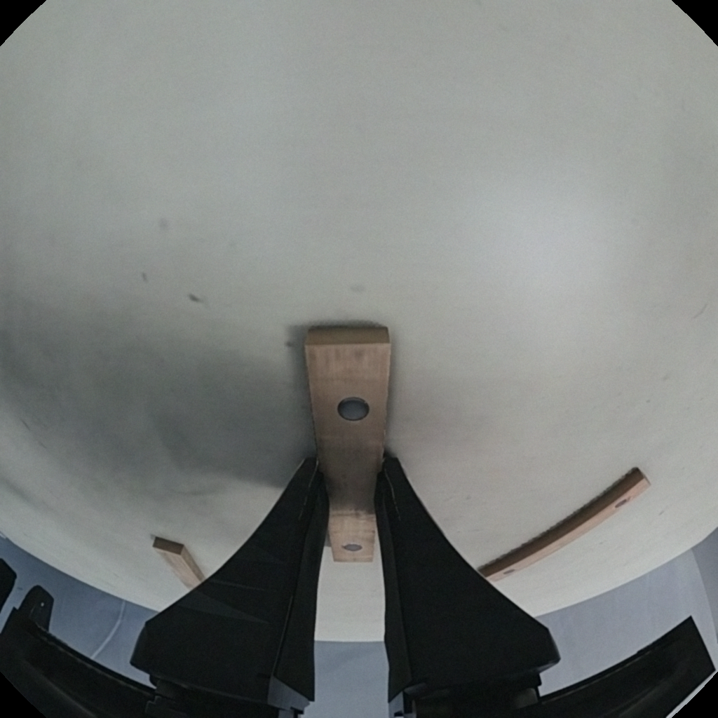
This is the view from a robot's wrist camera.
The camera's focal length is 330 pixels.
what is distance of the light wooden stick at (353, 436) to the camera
78 mm
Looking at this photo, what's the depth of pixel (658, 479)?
120 mm
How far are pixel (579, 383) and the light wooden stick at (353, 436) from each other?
66 mm
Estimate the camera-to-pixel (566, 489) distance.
112 mm
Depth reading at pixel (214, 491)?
107 mm
